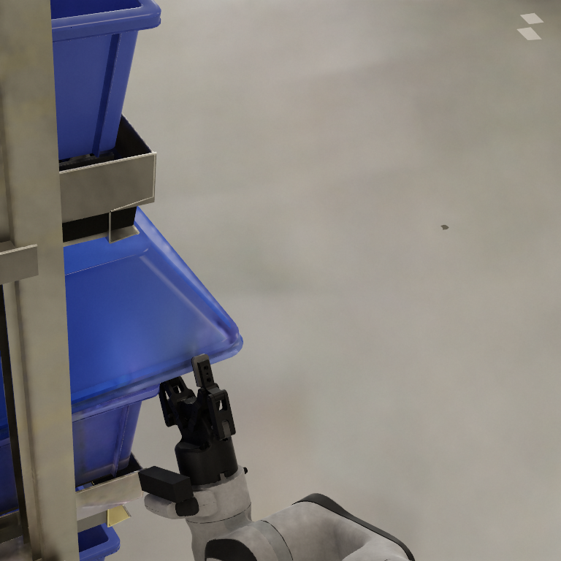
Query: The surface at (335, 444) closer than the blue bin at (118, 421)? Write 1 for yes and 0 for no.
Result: 0
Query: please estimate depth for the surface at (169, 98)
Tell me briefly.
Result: It's about 3.42m away.
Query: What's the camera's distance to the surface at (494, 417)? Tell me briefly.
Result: Close to 2.79m.
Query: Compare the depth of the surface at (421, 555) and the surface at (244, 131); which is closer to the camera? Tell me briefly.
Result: It's the surface at (421, 555).
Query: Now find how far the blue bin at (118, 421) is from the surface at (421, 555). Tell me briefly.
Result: 1.12m or so.
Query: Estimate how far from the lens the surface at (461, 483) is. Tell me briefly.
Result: It's about 2.66m away.
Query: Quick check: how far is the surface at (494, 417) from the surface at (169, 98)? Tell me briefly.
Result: The distance is about 1.28m.
